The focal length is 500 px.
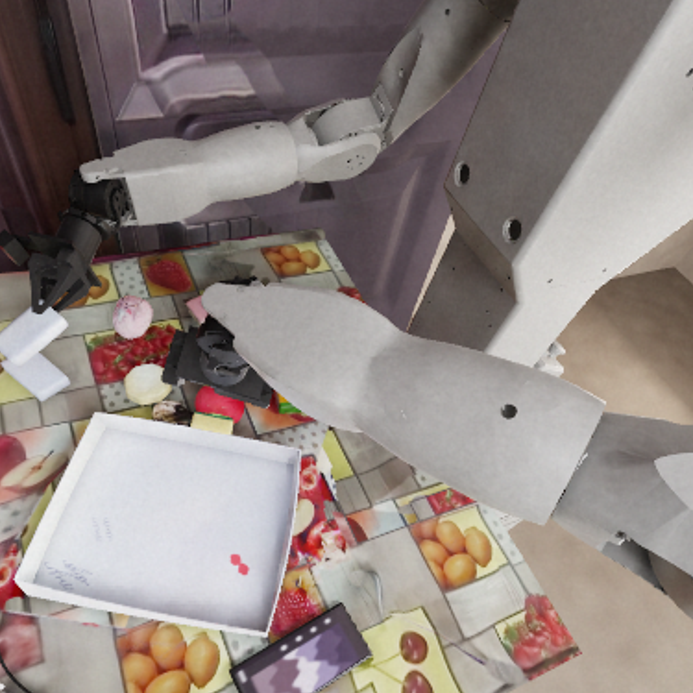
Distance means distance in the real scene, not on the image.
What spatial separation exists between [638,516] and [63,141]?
999 mm

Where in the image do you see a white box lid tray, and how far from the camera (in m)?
[124,475], 0.656 m

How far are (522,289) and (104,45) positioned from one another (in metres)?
0.835

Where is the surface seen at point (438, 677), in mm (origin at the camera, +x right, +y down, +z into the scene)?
(115, 415, 575)

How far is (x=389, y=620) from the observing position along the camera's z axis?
609mm

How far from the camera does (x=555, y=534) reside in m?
1.602

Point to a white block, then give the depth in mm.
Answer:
(45,329), 669 mm

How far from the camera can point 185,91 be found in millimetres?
1080

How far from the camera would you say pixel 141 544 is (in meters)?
0.597

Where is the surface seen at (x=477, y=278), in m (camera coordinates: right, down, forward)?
(0.198, -0.093, 0.827)

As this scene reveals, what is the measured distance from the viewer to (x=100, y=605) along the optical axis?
20.42 inches

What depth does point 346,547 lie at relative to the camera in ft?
2.175

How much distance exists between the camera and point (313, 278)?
102.5 cm

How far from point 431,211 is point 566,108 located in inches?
41.21

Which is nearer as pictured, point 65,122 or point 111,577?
point 111,577

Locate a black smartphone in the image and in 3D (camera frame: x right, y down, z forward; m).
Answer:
(267, 692), at (-0.090, 0.396, 0.508)

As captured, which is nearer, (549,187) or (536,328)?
(549,187)

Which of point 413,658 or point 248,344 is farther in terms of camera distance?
point 413,658

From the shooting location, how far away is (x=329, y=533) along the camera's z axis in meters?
0.672

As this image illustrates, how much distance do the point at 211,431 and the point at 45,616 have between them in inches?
11.98
